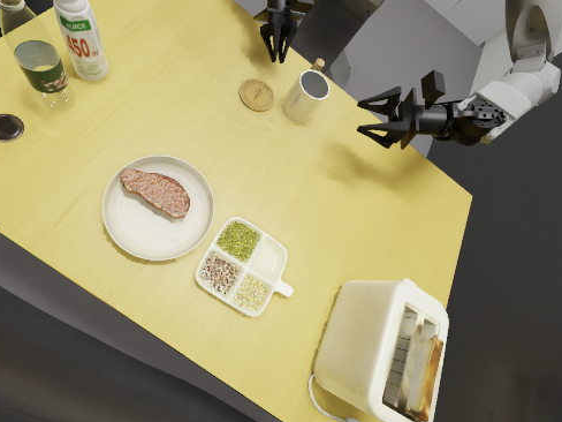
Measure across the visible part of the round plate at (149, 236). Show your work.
Real span ≈ 21.1 cm
Edges: (102, 208), (213, 208)
Apparent span = 213 - 102 = 111 px
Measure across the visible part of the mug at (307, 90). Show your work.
Real span ≈ 8.1 cm
Edges: (296, 80), (321, 103)
Apparent span = √((321 - 296)² + (103 - 80)²) = 34 px
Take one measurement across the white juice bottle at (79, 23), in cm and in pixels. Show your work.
Real span ≈ 6.5 cm
Edges: (60, 30), (95, 18)
Apparent span = √((95 - 60)² + (30 - 18)²) = 37 px
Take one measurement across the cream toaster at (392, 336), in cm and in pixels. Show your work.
Real span ≈ 22.3 cm
Edges: (367, 412), (411, 281)
Apparent span = √((411 - 367)² + (412 - 281)²) = 138 px
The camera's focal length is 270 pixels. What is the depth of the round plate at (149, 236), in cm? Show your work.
Depth = focal length · real span / apparent span = 270 · 21.1 / 111 = 51.3 cm
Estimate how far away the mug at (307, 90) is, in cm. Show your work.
Depth = focal length · real span / apparent span = 270 · 8.1 / 34 = 64.3 cm
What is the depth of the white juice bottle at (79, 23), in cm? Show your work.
Depth = focal length · real span / apparent span = 270 · 6.5 / 37 = 47.4 cm
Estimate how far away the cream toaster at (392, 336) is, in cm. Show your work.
Depth = focal length · real span / apparent span = 270 · 22.3 / 138 = 43.6 cm
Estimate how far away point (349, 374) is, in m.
0.459
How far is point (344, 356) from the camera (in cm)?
48.8
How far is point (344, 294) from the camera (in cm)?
58.6
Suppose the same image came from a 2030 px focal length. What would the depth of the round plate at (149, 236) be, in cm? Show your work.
Depth = focal length · real span / apparent span = 2030 · 21.1 / 111 = 385.9 cm
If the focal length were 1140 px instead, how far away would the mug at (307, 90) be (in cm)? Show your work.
Depth = focal length · real span / apparent span = 1140 · 8.1 / 34 = 271.6 cm
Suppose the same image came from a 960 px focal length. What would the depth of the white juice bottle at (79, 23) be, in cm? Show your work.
Depth = focal length · real span / apparent span = 960 · 6.5 / 37 = 168.6 cm
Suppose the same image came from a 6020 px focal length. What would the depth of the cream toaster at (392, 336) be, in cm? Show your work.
Depth = focal length · real span / apparent span = 6020 · 22.3 / 138 = 972.8 cm
